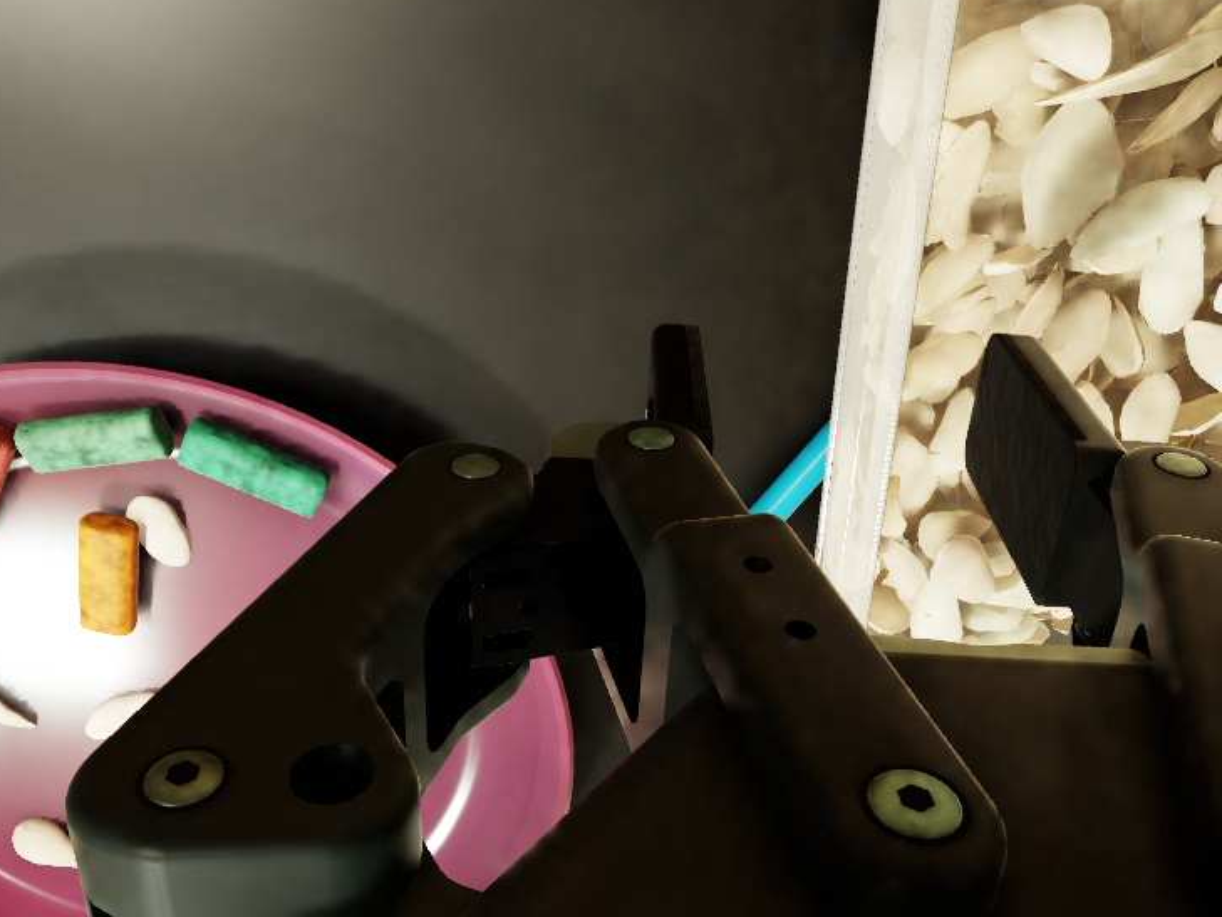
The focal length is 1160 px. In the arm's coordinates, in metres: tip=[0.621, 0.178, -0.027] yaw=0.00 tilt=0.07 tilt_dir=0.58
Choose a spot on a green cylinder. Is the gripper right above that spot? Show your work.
Green cylinder: at (64, 433)
Going straight down, the gripper lands at: (760, 256)
Gap right in the picture ≈ -0.134 m
Gap up in the picture ≈ -0.036 m
Picture right, in the arm's axes = (cos(yaw), sin(yaw)) = (cos(0.00), sin(0.00)) = (1.000, 0.000)
Picture up, in the arm's axes = (-sin(yaw), cos(yaw)) = (0.000, 1.000)
Move = gap right × picture right + gap up × picture up = -0.134 × (1.000, 0.000) + (-0.036) × (0.000, 1.000) = (-0.134, -0.036) m
Goal = tip + move = (0.621, 0.178) + (-0.134, -0.036) = (0.487, 0.142) m
Distance to move = √((-0.134)² + (-0.036)²) = 0.139 m
Lined up (within 0.02 m)? 0.139 ≥ 0.02, so no
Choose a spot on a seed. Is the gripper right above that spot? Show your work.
Seed: at (1150, 220)
Going straight down, the gripper lands at: (760, 256)
Gap right in the picture ≈ 0.051 m
Gap up in the picture ≈ 0.021 m
Picture right, in the arm's axes = (cos(yaw), sin(yaw)) = (cos(0.00), sin(0.00)) = (1.000, 0.000)
Picture up, in the arm's axes = (-sin(yaw), cos(yaw)) = (0.000, 1.000)
Move = gap right × picture right + gap up × picture up = 0.051 × (1.000, 0.000) + 0.021 × (0.000, 1.000) = (0.051, 0.021) m
Goal = tip + move = (0.621, 0.178) + (0.051, 0.021) = (0.672, 0.199) m
Distance to move = √(0.051² + 0.021²) = 0.055 m
Lined up (within 0.02 m)? 0.055 ≥ 0.02, so no
